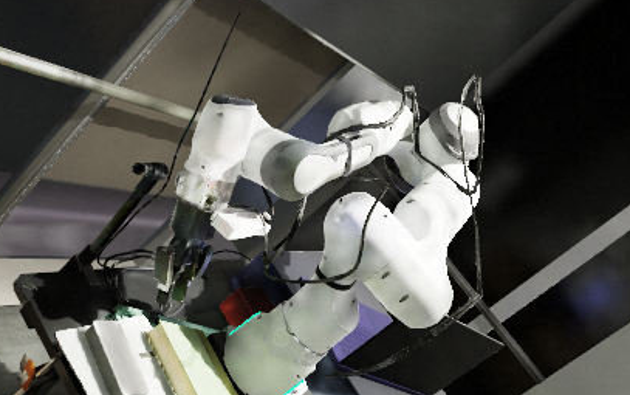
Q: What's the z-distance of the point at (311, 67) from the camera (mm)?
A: 2604 millimeters
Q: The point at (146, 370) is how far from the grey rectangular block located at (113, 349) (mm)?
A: 86 millimeters
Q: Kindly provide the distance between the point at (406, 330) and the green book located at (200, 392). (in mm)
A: 494 millimeters
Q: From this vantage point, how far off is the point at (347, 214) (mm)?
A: 1115 millimeters
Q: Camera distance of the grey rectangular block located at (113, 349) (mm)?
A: 989 millimeters
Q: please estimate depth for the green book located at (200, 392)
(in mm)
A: 1046 millimeters
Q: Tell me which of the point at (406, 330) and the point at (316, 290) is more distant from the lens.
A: the point at (406, 330)
